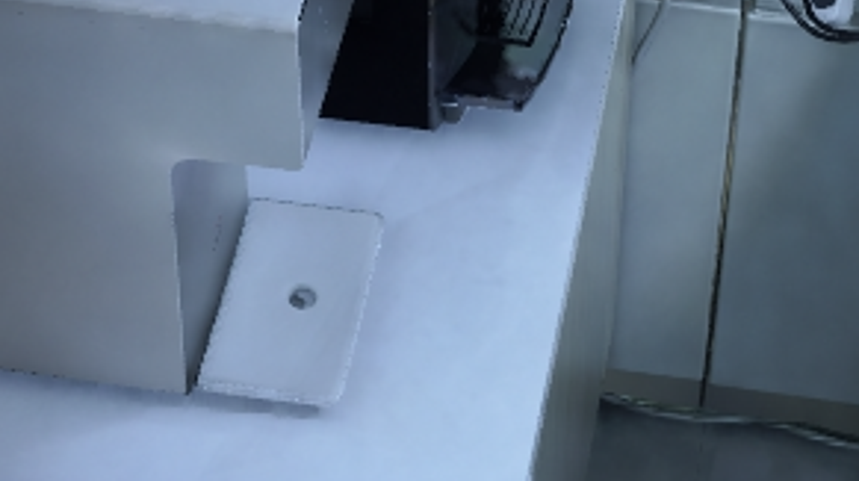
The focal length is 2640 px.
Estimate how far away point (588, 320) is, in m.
2.429
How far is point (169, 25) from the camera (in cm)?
162.6
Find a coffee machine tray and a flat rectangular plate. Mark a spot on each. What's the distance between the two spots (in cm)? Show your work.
Coffee machine tray: at (500, 69), depth ≈ 208.5 cm
Flat rectangular plate: at (258, 317), depth ≈ 191.7 cm
Difference in the image plane ≈ 24.3 cm
Depth difference = 208.5 - 191.7 = 16.8 cm
Total distance = sqrt(difference in the image plane^2 + depth difference^2) = sqrt(24.3^2 + 16.8^2) = 29.5 cm
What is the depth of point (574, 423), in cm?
241.1
